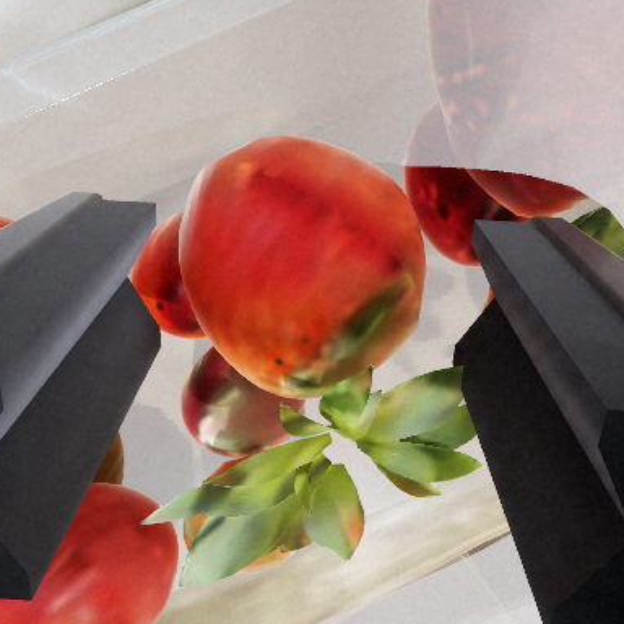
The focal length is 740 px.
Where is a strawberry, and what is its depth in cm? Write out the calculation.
Pixel: (296, 301)
Opposite edges: (252, 141), (319, 544)
Span in the image = √((319 − 252)² + (544 − 141)²) = 409 px
Physical span ≈ 5.9 cm
Depth = focal length × physical span / span in the image = 740 × 5.9 / 409 = 10.7 cm
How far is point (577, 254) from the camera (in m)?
0.083
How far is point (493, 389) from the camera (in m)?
0.090
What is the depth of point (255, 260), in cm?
9.9
